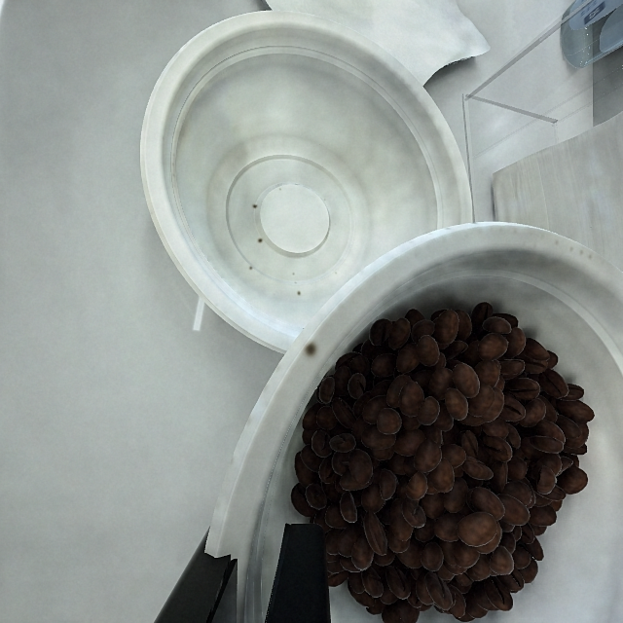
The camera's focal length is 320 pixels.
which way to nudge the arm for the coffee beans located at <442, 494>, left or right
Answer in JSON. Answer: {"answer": "right"}
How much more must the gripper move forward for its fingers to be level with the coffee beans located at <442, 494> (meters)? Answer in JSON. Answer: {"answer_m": 0.041}
